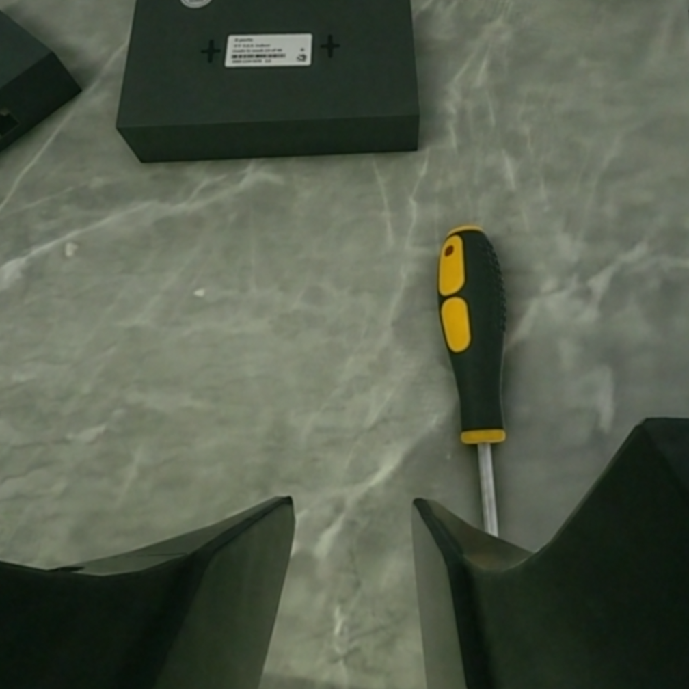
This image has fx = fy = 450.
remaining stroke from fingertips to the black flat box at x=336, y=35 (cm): 22.6
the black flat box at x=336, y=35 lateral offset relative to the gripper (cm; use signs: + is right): -1.9
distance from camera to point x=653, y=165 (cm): 25.4
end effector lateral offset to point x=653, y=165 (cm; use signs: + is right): +15.8
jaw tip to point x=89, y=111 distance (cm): 28.9
